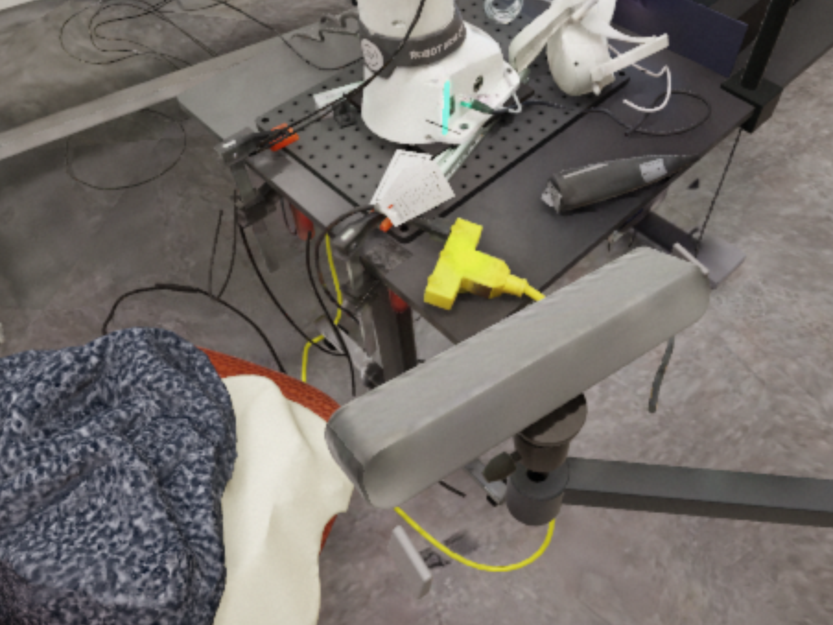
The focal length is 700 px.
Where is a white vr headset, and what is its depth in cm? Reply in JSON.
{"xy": [570, 32], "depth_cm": 91.8}
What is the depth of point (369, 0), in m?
0.756
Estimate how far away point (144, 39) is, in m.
2.350
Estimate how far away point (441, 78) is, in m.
0.827
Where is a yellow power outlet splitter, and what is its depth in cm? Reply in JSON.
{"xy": [494, 275], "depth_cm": 77.9}
